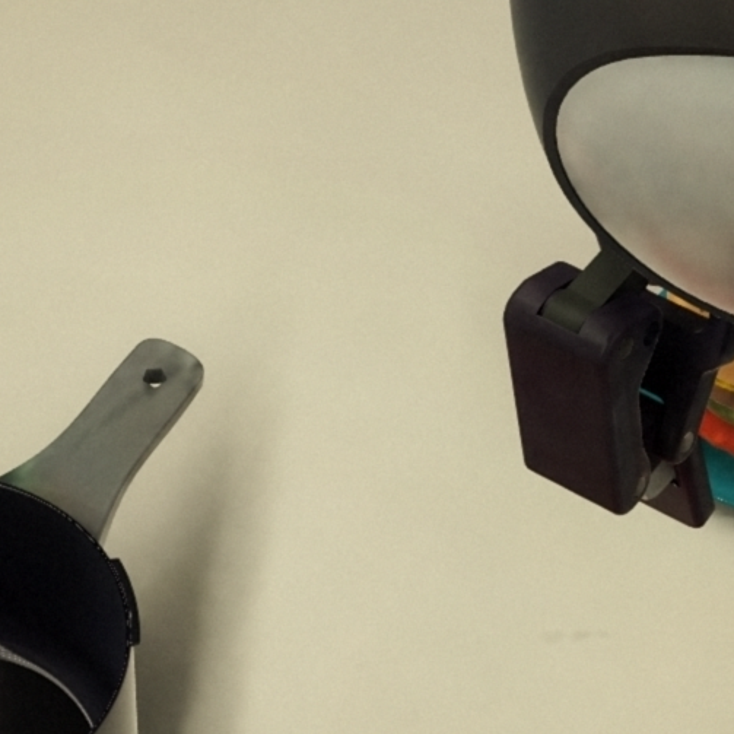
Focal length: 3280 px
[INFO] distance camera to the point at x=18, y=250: 43.3 in
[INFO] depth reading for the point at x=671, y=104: 18.7 in
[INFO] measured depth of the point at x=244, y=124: 44.3 in
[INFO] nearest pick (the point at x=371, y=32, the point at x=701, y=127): The point at x=701, y=127
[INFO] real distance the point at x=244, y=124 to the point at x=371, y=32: 2.3 in
